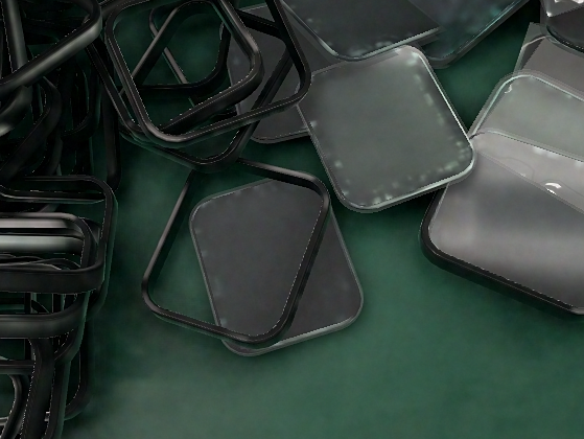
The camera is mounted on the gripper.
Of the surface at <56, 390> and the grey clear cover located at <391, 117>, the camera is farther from the grey clear cover located at <391, 117>.
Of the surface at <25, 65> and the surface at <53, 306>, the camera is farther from the surface at <53, 306>.
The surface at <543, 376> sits 16.9 cm from the camera.
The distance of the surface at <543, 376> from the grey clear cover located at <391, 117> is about 6.8 cm.
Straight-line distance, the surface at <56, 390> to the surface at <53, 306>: 2.7 cm.
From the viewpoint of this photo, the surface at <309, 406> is 16.9 cm away.
